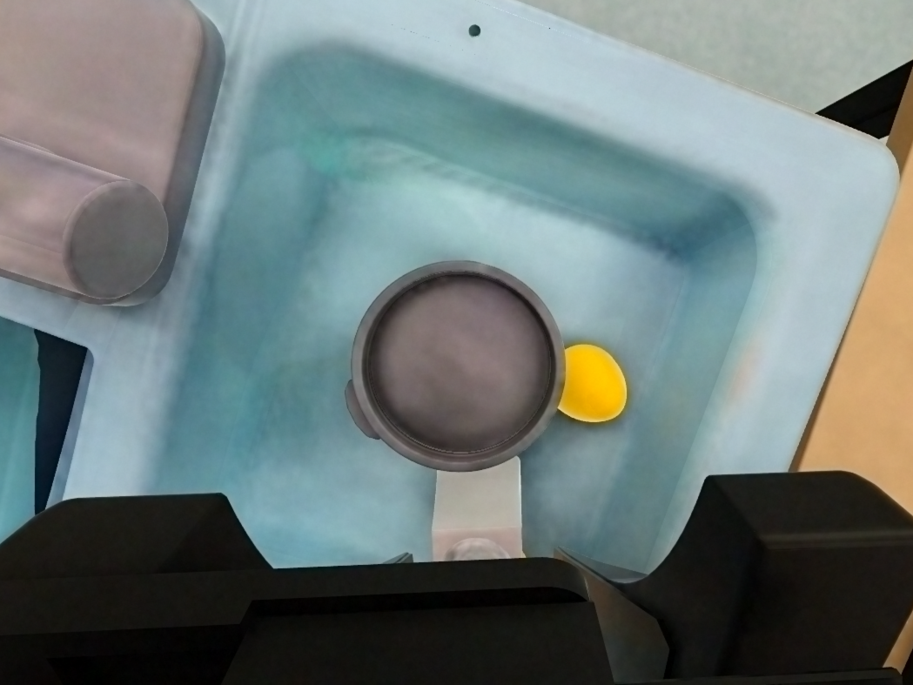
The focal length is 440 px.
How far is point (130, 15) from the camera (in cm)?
11.4
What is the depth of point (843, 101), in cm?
39.8
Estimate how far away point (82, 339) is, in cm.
13.2
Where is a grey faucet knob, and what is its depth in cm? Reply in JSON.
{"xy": [2, 202], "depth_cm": 7.8}
